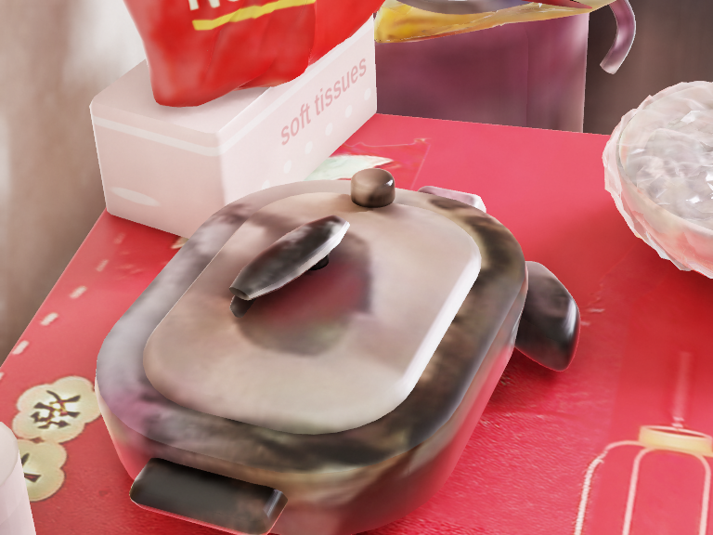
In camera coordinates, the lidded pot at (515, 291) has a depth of 85 cm.
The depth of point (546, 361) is 87 cm.
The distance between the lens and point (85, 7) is 108 cm.
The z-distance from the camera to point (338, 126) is 110 cm.
